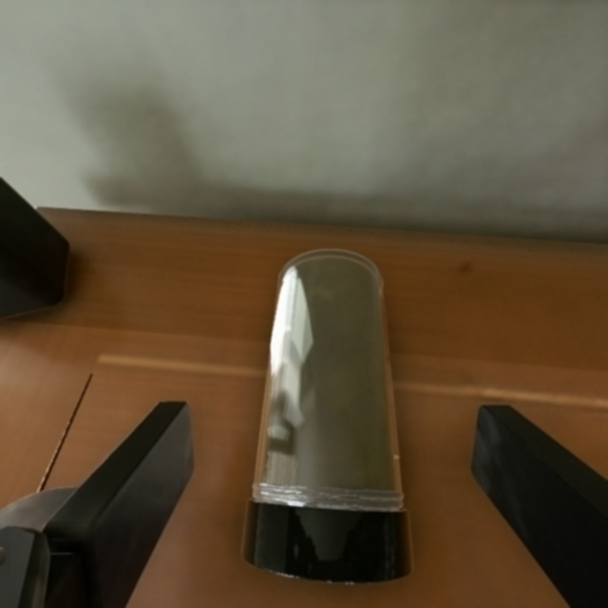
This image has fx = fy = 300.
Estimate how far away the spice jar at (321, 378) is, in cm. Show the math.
True span: about 3.9 cm
Endpoints: (267, 375), (392, 382)
Span in the image = sqrt((392 - 267)^2 + (382 - 375)^2) = 125 px
Depth = focal length * true span / span in the image = 300 * 3.9 / 125 = 9.4 cm
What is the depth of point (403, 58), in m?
0.128
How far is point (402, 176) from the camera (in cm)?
17.6
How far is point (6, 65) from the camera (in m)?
0.144
